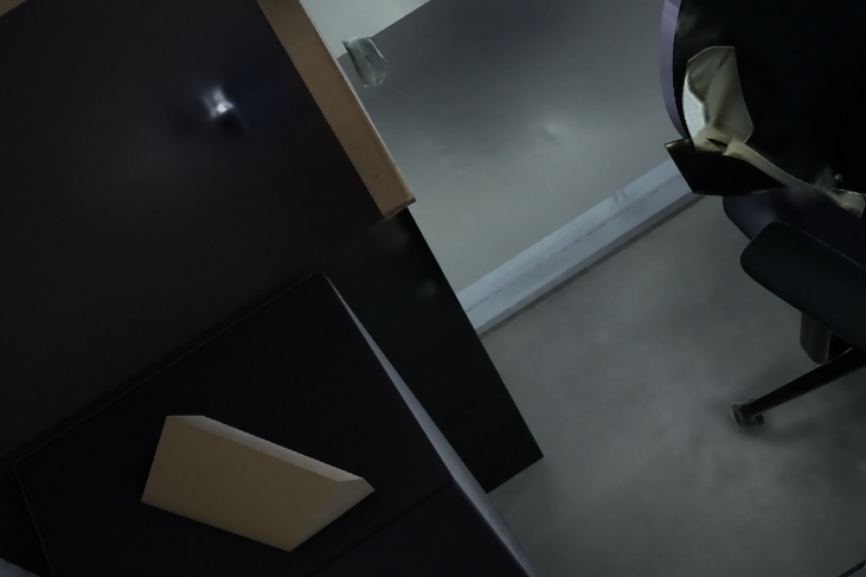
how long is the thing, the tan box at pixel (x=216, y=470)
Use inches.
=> It's 8.2 inches long.
